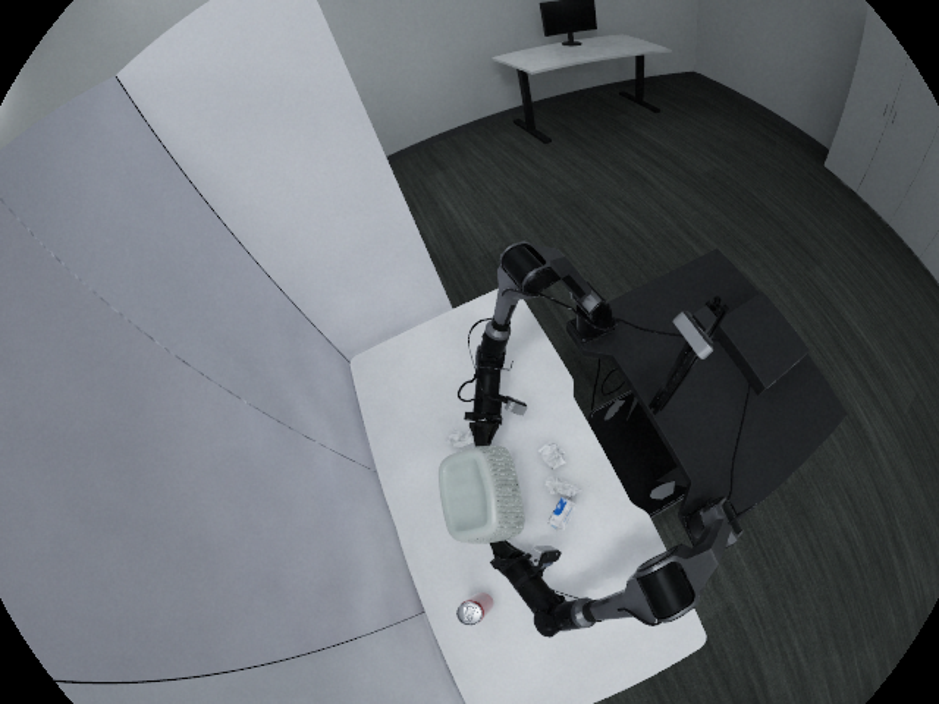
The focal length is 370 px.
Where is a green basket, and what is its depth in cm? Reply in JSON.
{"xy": [467, 515], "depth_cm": 67.0}
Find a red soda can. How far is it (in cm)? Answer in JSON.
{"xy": [479, 607], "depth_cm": 61.2}
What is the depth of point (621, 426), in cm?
144.2
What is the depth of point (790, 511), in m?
1.14
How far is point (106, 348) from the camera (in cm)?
26.9
